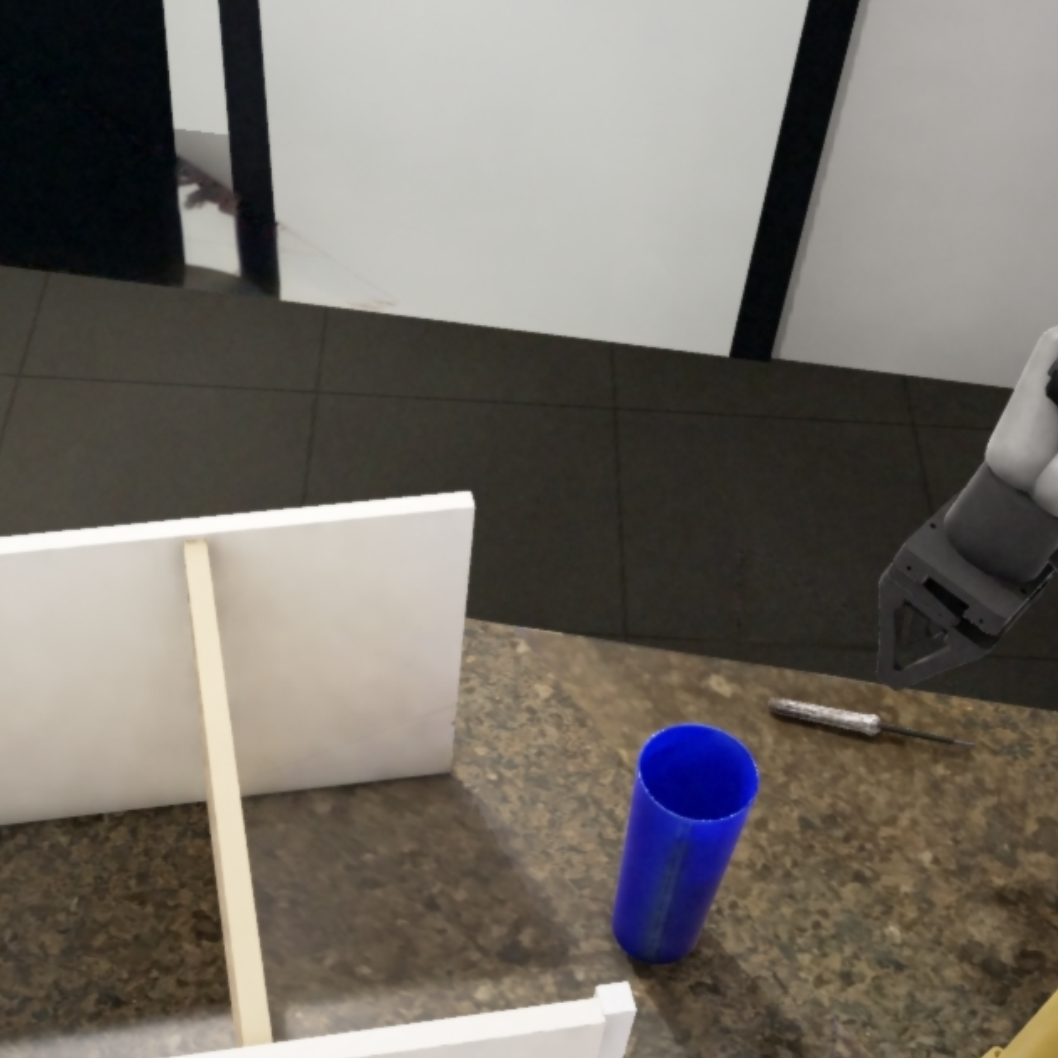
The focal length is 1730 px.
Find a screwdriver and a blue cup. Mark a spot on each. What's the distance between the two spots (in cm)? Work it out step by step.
Screwdriver: at (815, 711), depth ≈ 113.3 cm
Blue cup: at (664, 847), depth ≈ 92.5 cm
Difference across the image ≈ 14.4 cm
Depth difference = 113.3 - 92.5 = 20.8 cm
Total distance = √(difference across the image² + depth difference²) = √(14.4² + 20.8²) = 25.3 cm
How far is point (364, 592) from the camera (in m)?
0.96
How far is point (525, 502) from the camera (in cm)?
253.3
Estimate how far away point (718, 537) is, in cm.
250.0
